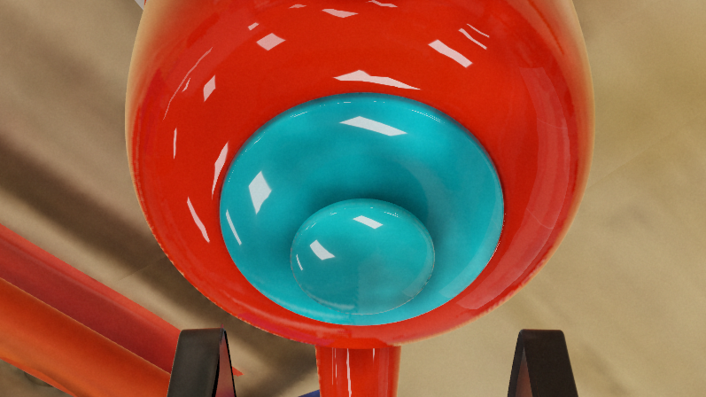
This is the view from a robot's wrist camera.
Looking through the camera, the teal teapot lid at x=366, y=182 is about 16 cm away.
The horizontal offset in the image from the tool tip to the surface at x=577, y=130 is 4 cm to the right.
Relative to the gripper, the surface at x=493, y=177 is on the right.
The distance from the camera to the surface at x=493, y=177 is 16 cm.
